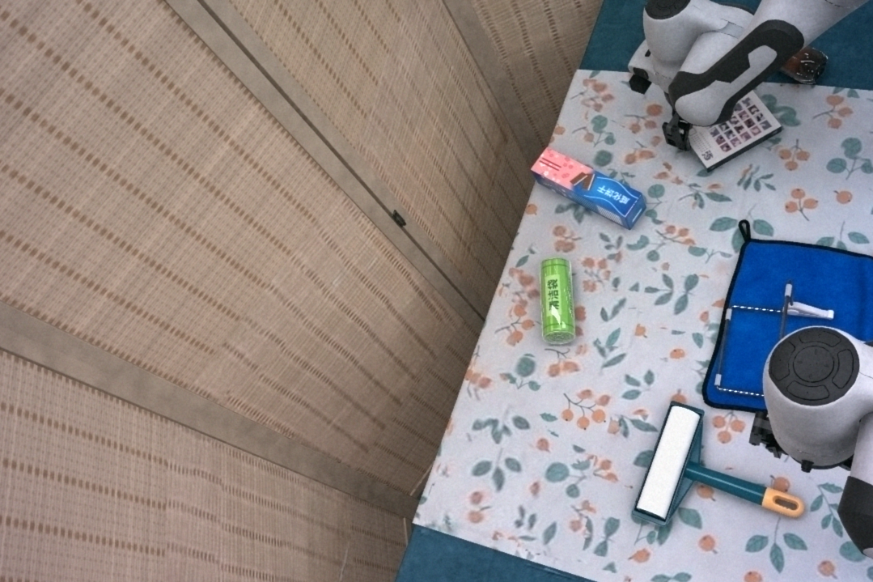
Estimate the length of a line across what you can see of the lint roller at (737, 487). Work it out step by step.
Actual size ≈ 22.4 cm
Edge pixels: (651, 457), (803, 511)
Apparent size = sqrt((803 - 651)^2 + (511 - 457)^2) = 161 px
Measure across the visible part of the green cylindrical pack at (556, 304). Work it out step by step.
Actual size ≈ 14.7 cm
Edge pixels: (554, 257), (559, 343)
Apparent size = sqrt((559 - 554)^2 + (343 - 257)^2) = 86 px
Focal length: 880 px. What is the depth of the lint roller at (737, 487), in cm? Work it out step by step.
Depth = focal length * actual size / apparent size = 880 * 22.4 / 161 = 122.4 cm
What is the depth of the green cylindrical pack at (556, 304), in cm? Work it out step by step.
Depth = focal length * actual size / apparent size = 880 * 14.7 / 86 = 150.4 cm
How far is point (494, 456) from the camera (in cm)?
145.1
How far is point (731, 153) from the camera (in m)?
1.506
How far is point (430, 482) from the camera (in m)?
1.470
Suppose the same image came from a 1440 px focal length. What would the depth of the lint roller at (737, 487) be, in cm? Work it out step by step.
Depth = focal length * actual size / apparent size = 1440 * 22.4 / 161 = 200.3 cm
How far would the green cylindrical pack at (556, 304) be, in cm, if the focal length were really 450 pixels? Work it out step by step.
Depth = focal length * actual size / apparent size = 450 * 14.7 / 86 = 76.9 cm
